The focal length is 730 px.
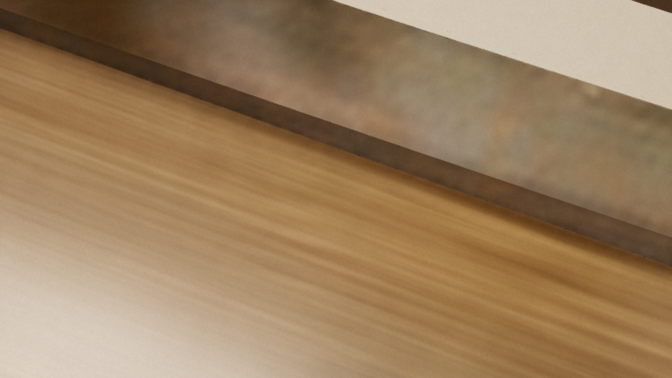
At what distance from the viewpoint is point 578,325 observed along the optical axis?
7.31 inches

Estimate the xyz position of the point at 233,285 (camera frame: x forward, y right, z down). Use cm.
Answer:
(18.8, -2.7, 2.5)

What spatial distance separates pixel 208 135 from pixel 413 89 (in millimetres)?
58

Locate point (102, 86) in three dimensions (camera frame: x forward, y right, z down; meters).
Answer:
(0.204, -0.065, -0.029)

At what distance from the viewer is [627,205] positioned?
0.195 m

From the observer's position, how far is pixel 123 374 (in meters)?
0.181

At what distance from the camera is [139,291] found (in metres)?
0.187

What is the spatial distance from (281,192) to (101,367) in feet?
0.207

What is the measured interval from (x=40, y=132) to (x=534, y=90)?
13.7 cm

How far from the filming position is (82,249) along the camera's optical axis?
0.624 ft

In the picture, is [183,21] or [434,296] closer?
[434,296]

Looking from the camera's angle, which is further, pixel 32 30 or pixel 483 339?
pixel 32 30

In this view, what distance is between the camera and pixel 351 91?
204 mm

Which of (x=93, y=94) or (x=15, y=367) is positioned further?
(x=93, y=94)

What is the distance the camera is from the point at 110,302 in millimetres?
186

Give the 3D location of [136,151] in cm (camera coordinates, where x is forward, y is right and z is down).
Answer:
(19.8, -5.4, -1.0)

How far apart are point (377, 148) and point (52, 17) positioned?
101 millimetres

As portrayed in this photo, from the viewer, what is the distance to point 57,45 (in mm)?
209

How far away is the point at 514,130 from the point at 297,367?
86mm

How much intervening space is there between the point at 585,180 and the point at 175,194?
4.35 inches

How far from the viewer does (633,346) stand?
0.604 feet
